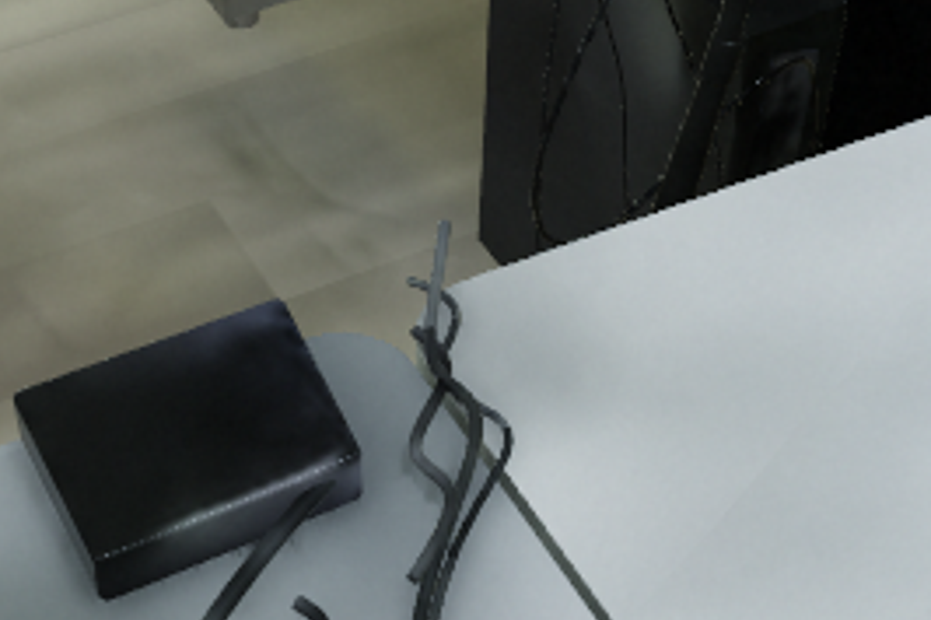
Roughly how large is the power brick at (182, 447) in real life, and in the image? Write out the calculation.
Actual size ≈ 11.9 cm
Edge pixels: (52, 500), (328, 388)
Size in the image = √((328 − 52)² + (500 − 388)²) = 298 px
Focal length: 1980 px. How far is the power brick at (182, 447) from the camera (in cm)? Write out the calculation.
Distance = focal length × actual size / size in the image = 1980 × 11.9 / 298 = 79.1 cm
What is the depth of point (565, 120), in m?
1.693
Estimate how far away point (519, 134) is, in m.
1.786
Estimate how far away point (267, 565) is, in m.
0.766
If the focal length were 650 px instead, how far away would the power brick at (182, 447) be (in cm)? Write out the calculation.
Distance = focal length × actual size / size in the image = 650 × 11.9 / 298 = 26.0 cm
